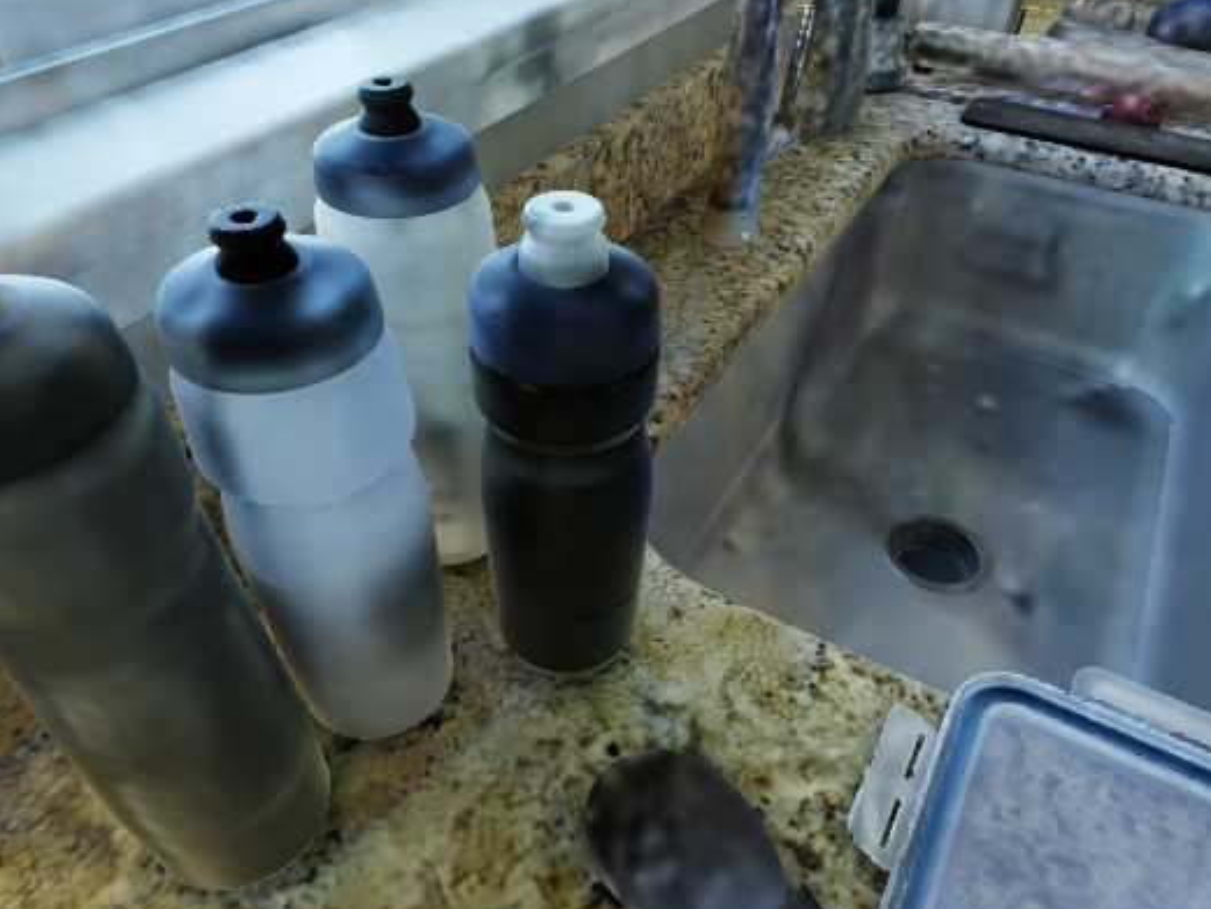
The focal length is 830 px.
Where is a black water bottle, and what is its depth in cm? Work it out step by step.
Location: (568, 461)
Edges: (484, 433), (647, 433)
Apparent size = 647 - 484 = 163 px
Real size ≈ 6.4 cm
Depth = focal length * real size / apparent size = 830 * 6.4 / 163 = 32.6 cm
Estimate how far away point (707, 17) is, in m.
0.752
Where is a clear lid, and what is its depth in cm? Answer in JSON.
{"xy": [1077, 840], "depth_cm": 35.3}
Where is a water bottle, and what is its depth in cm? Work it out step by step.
Location: (349, 484)
Edges: (220, 499), (410, 439)
Apparent size = sqrt((410 - 220)^2 + (499 - 439)^2) = 199 px
Real size ≈ 7.0 cm
Depth = focal length * real size / apparent size = 830 * 7.0 / 199 = 29.2 cm
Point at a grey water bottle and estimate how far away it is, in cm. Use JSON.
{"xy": [119, 677], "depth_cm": 22.7}
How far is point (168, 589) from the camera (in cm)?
22.5
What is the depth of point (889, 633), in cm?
74.1
